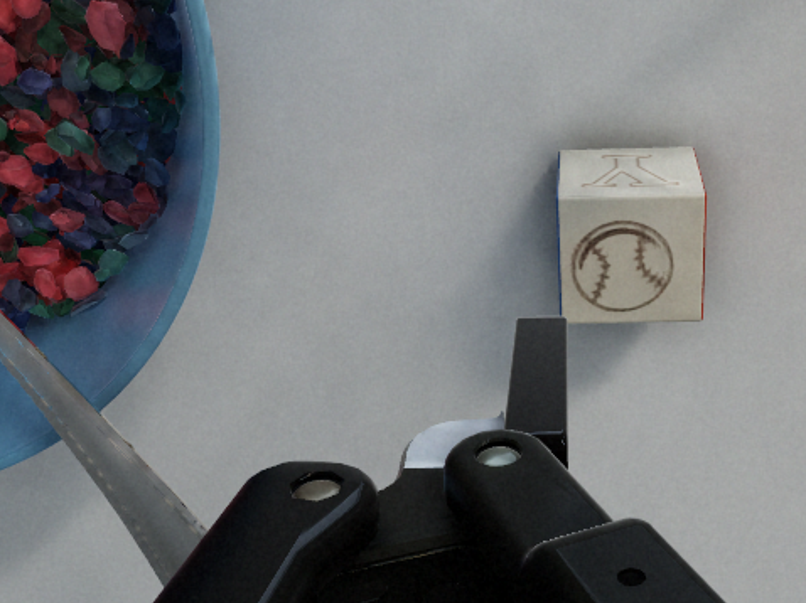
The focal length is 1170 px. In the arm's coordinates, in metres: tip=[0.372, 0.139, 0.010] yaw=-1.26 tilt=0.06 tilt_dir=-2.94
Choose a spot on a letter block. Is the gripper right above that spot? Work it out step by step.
Letter block: at (655, 204)
Spot straight below the gripper: (702, 144)
Offset right in the image: about -0.012 m
Offset up in the image: about -0.002 m
Image right, in the arm's axes = (cos(yaw), sin(yaw)) = (cos(-1.26), sin(-1.26)) = (0.306, -0.952)
Image up, in the arm's axes = (-sin(yaw), cos(yaw)) = (0.952, 0.306)
Move = offset right * image right + offset up * image up = -0.012 * (0.306, -0.952) + (-0.002) * (0.952, 0.306) = (-0.006, 0.011) m
New position = tip + move = (0.372, 0.139) + (-0.006, 0.011) = (0.366, 0.150) m
Distance to move = sqrt((-0.006)^2 + 0.011^2) = 0.013 m
Lined up (within 0.02 m)? 0.013 < 0.02, so yes
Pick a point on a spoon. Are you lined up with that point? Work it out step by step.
Spoon: at (172, 517)
Spot straight below the gripper: (702, 144)
Offset right in the image: about -0.095 m
Offset up in the image: about -0.031 m
Image right, in the arm's axes = (cos(yaw), sin(yaw)) = (cos(-1.26), sin(-1.26)) = (0.306, -0.952)
Image up, in the arm's axes = (-sin(yaw), cos(yaw)) = (0.952, 0.306)
Move = offset right * image right + offset up * image up = -0.095 * (0.306, -0.952) + (-0.031) * (0.952, 0.306) = (-0.059, 0.081) m
New position = tip + move = (0.372, 0.139) + (-0.059, 0.081) = (0.313, 0.220) m
Distance to move = sqrt((-0.059)^2 + 0.081^2) = 0.100 m
Lined up (within 0.02 m)? 0.100 >= 0.02, so no
